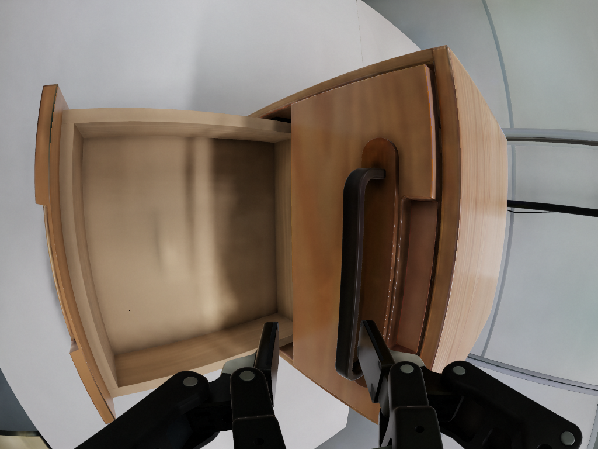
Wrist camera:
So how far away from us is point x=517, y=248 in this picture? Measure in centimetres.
77.2 cm
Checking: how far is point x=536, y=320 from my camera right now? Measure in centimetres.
69.8 cm
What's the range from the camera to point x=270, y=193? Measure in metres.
0.365 m
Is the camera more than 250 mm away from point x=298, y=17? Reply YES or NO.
YES
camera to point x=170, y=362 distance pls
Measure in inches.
9.8 in
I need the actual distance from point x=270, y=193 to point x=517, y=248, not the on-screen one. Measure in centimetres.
100.7 cm
